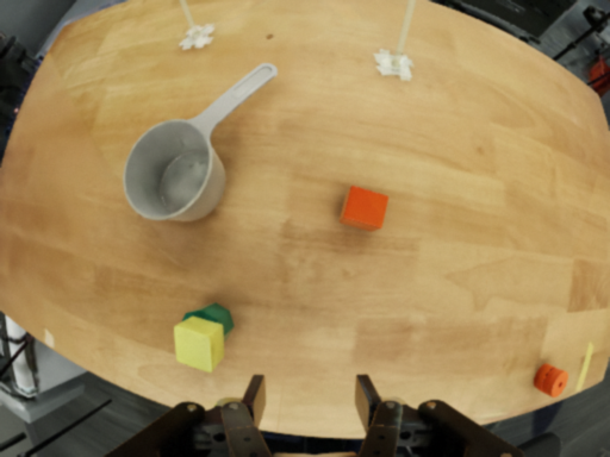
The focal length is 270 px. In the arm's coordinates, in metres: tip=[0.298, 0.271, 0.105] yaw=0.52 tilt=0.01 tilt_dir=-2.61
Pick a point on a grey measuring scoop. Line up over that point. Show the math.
Grey measuring scoop: pixel (194, 176)
Spot straight below the gripper: (309, 343)
Gap right in the image ≈ -0.114 m
Gap up in the image ≈ 0.160 m
Image right, in the arm's axes = (cos(yaw), sin(yaw)) = (cos(0.52), sin(0.52)) = (0.868, 0.497)
Image up, in the arm's axes = (-sin(yaw), cos(yaw)) = (-0.497, 0.868)
Move = gap right × image right + gap up × image up = -0.114 × (0.868, 0.497) + 0.160 × (-0.497, 0.868) = (-0.178, 0.082) m
Target = tip + move = (0.298, 0.271) + (-0.178, 0.082) = (0.120, 0.353) m
Distance to move = √((-0.178)² + 0.082²) = 0.196 m
Already lined up (within 0.02 m)? 0.196 ≥ 0.02, so no
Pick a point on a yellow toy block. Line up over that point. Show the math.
Yellow toy block: pixel (206, 335)
Spot straight below the gripper: (309, 343)
Gap right in the image ≈ -0.071 m
Gap up in the image ≈ 0.027 m
Image right, in the arm's axes = (cos(yaw), sin(yaw)) = (cos(0.52), sin(0.52)) = (0.868, 0.497)
Image up, in the arm's axes = (-sin(yaw), cos(yaw)) = (-0.497, 0.868)
Move = gap right × image right + gap up × image up = -0.071 × (0.868, 0.497) + 0.027 × (-0.497, 0.868) = (-0.075, -0.012) m
Target = tip + move = (0.298, 0.271) + (-0.075, -0.012) = (0.223, 0.259) m
Distance to move = √((-0.075)² + (-0.012)²) = 0.076 m
Already lined up (within 0.02 m)? 0.076 ≥ 0.02, so no
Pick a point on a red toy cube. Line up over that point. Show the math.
Red toy cube: pixel (358, 211)
Spot straight below the gripper: (309, 343)
Gap right in the image ≈ 0.039 m
Gap up in the image ≈ 0.118 m
Image right, in the arm's axes = (cos(yaw), sin(yaw)) = (cos(0.52), sin(0.52)) = (0.868, 0.497)
Image up, in the arm's axes = (-sin(yaw), cos(yaw)) = (-0.497, 0.868)
Move = gap right × image right + gap up × image up = 0.039 × (0.868, 0.497) + 0.118 × (-0.497, 0.868) = (-0.025, 0.122) m
Target = tip + move = (0.298, 0.271) + (-0.025, 0.122) = (0.273, 0.393) m
Distance to move = √((-0.025)² + 0.122²) = 0.125 m
Already lined up (within 0.02 m)? 0.125 ≥ 0.02, so no
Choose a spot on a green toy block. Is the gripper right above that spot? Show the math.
Green toy block: pixel (213, 313)
Spot straight below the gripper: (309, 343)
Gap right in the image ≈ -0.080 m
Gap up in the image ≈ 0.033 m
Image right, in the arm's axes = (cos(yaw), sin(yaw)) = (cos(0.52), sin(0.52)) = (0.868, 0.497)
Image up, in the arm's axes = (-sin(yaw), cos(yaw)) = (-0.497, 0.868)
Move = gap right × image right + gap up × image up = -0.080 × (0.868, 0.497) + 0.033 × (-0.497, 0.868) = (-0.086, -0.011) m
Target = tip + move = (0.298, 0.271) + (-0.086, -0.011) = (0.212, 0.260) m
Distance to move = √((-0.086)² + (-0.011)²) = 0.087 m
Lined up (within 0.02 m)? 0.087 ≥ 0.02, so no
